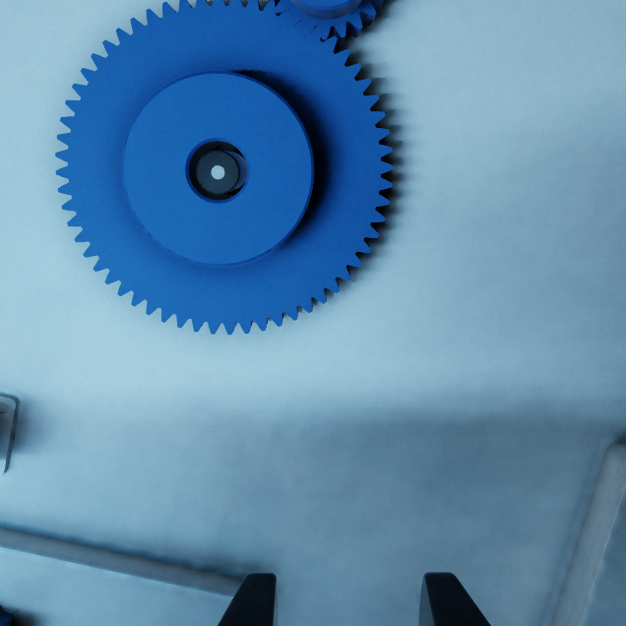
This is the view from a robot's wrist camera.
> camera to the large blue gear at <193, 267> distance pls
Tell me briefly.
Roughly 150 millimetres from the viewpoint.
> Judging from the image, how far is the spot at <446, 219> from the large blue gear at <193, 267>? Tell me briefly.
Best guess: 51 millimetres.
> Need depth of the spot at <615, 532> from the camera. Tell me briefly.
156 millimetres or so.
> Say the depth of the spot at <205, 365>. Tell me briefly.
I'd estimate 164 millimetres.
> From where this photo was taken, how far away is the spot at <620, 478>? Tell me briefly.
Maybe 157 millimetres.
